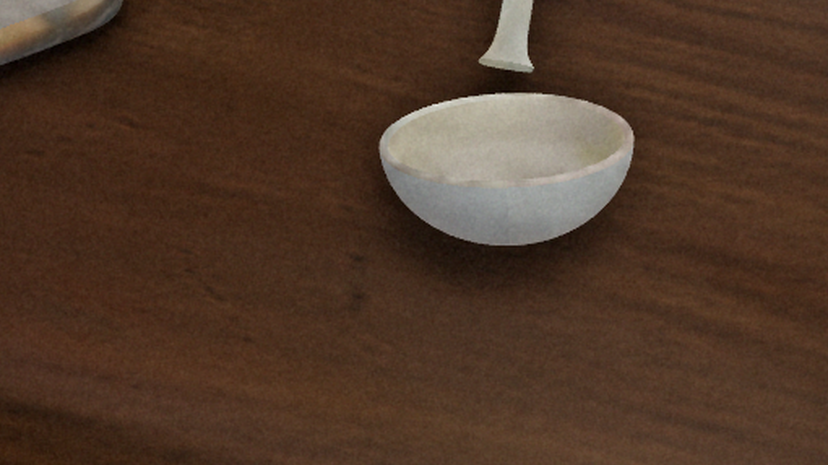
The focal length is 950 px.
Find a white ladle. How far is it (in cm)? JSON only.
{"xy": [487, 166], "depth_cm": 19.6}
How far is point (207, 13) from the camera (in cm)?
21.4
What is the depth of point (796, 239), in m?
0.19
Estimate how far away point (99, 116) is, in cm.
20.1
